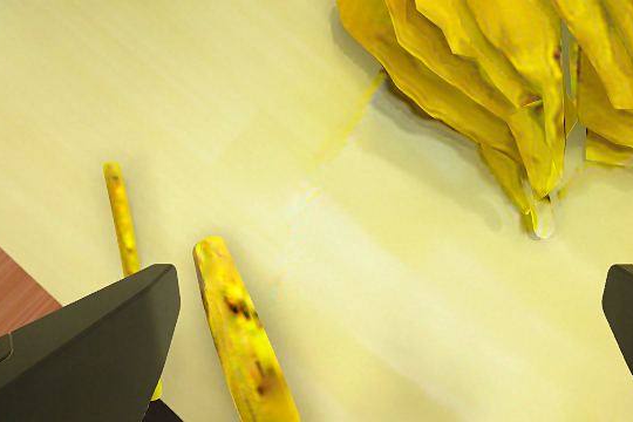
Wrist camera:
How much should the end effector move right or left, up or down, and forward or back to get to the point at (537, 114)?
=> 2.7 inches right; 0.4 inches up; 4.7 inches forward.
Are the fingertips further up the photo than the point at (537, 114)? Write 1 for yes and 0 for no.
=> 0.
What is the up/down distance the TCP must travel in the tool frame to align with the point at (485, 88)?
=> 0.8 inches up.
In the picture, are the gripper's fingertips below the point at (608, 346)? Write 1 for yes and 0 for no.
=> 0.
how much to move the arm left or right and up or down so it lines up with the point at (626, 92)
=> 3.7 inches right; 0.9 inches up.
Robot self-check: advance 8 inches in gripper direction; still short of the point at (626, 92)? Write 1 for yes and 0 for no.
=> 0
